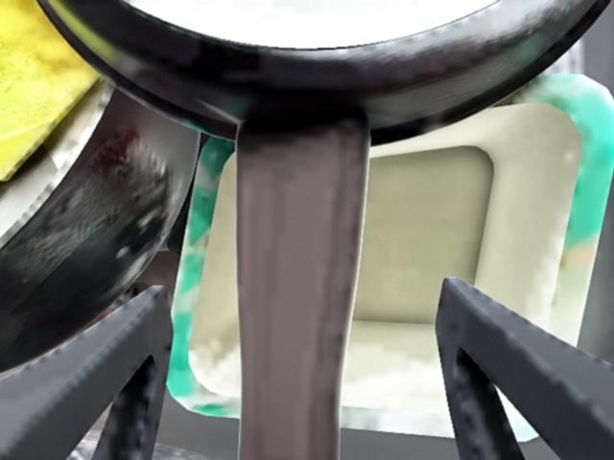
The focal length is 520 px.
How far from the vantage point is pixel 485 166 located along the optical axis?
19.4cm

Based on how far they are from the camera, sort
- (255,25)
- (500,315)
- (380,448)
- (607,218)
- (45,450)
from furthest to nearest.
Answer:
(607,218)
(380,448)
(255,25)
(500,315)
(45,450)

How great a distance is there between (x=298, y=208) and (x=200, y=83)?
3.6cm

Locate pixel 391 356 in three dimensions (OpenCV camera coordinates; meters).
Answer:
(0.030, 0.044, 0.180)

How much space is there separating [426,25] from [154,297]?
78 millimetres

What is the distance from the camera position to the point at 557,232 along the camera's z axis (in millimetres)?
140

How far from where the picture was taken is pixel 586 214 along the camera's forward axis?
134 mm

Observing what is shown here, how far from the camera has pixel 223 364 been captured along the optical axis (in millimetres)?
171

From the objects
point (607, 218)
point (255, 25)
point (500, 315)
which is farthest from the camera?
point (607, 218)

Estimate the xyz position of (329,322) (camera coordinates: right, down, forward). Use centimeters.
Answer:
(0.5, 2.0, 11.2)

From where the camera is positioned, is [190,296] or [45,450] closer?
[45,450]

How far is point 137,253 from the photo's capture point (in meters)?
0.18

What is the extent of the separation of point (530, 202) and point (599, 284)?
3.23 inches

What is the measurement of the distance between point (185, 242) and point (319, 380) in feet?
0.21

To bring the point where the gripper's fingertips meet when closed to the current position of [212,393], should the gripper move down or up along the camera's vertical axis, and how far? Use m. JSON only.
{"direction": "down", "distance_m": 0.034}

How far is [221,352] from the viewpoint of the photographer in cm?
17.4

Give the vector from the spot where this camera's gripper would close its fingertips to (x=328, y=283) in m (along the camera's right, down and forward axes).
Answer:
(0.006, -0.005, 0.003)

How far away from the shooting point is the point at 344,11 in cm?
10.7

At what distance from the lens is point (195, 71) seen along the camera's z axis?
0.11 m

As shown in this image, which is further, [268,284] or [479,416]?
[268,284]

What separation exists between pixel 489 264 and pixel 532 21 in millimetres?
95

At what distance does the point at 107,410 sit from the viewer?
211mm

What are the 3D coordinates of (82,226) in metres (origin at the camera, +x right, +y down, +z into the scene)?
(-0.065, -0.001, 0.149)

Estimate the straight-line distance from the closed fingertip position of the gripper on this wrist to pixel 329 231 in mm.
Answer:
18

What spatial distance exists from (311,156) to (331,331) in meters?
0.04

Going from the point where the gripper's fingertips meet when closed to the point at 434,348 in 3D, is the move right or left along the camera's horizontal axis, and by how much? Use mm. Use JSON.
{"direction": "right", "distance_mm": 46}

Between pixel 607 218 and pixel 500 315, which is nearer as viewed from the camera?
pixel 500 315
